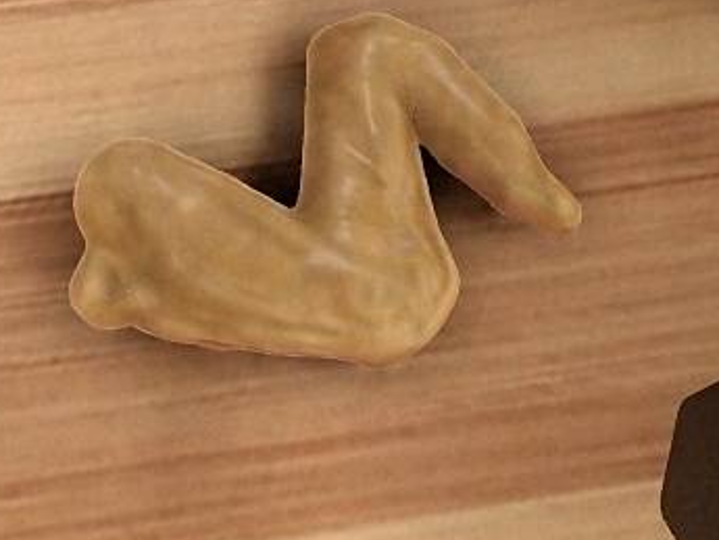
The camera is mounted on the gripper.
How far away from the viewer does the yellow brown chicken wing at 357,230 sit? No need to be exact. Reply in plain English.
5 in.
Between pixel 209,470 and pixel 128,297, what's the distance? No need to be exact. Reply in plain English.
Roughly 1 in.
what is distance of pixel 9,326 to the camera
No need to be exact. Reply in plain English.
Roughly 5 in from the viewpoint.
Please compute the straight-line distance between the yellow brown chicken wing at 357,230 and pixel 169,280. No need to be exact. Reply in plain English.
My estimate is 1 in.
